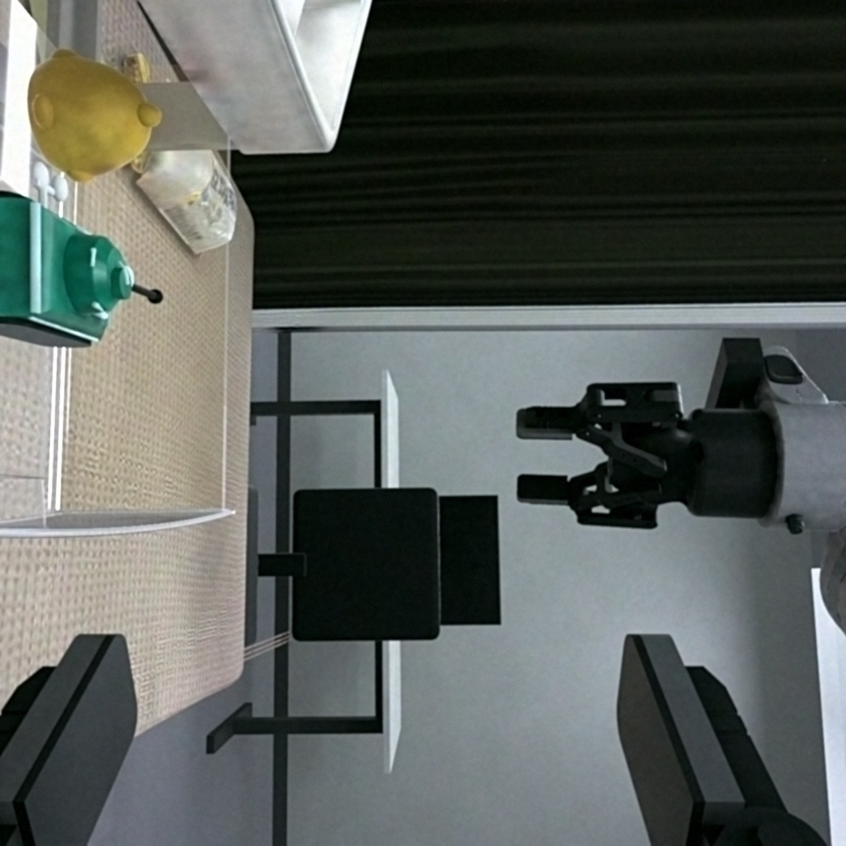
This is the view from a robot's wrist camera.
the green toy tank position wrt fingertips (centimeters; positive means right and down and forward)	(-8.2, -5.0, +8.8)
gripper aim correction toward the yellow toy seen at (68, 124) (centimeters; positive means right and down)	(-9.1, -8.4)
Wrist camera up/down from the gripper's centerline toward the surface at (263, 108)	up
TCP correction for the surface at (38, 176) (centimeters; use signs: + is right and down)	(-9.2, -7.2)
lateral correction for the surface at (263, 108)	left
